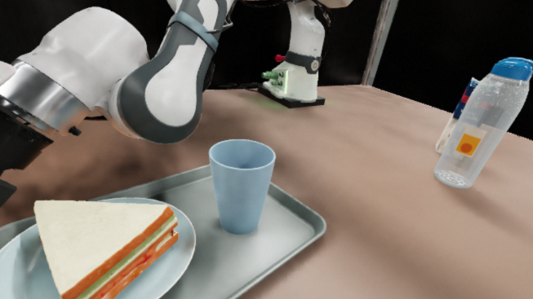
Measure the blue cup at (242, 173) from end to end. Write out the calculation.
Actual size ~ 13.0 cm
Opposite edges: (242, 139), (242, 234)
Apparent size = 234 - 139 = 95 px
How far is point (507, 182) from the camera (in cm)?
63.9
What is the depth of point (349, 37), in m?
1.229
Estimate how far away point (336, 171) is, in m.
0.561
